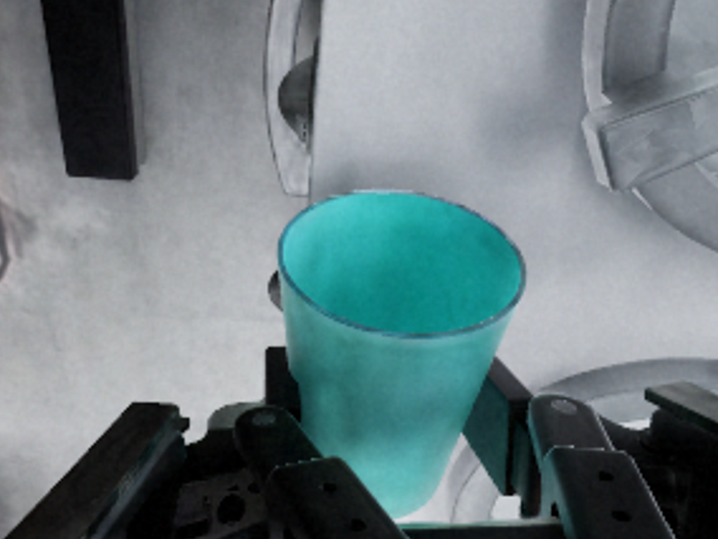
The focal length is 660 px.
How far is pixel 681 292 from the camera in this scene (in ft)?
0.65

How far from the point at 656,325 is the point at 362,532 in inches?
5.85

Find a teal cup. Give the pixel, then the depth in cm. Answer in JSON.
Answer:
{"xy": [408, 292], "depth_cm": 16.8}

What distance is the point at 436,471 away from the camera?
0.510ft

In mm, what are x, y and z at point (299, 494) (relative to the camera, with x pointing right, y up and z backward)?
(-9, -32, -92)

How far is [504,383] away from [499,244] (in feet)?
0.10

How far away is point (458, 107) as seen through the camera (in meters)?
0.17

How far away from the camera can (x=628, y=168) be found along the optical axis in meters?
0.15

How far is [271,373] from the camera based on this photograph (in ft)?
0.48

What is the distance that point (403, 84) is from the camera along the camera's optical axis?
164mm

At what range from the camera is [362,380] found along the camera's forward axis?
12.6cm

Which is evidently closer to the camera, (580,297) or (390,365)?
(390,365)

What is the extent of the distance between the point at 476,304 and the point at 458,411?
2.7cm

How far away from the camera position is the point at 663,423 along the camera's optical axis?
0.411 feet

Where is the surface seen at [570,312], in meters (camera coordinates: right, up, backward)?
(0.060, -0.013, -0.203)

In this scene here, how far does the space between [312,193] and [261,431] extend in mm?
80

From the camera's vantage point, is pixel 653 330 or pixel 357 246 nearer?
pixel 357 246

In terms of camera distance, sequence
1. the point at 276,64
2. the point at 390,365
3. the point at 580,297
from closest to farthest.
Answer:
the point at 390,365
the point at 580,297
the point at 276,64
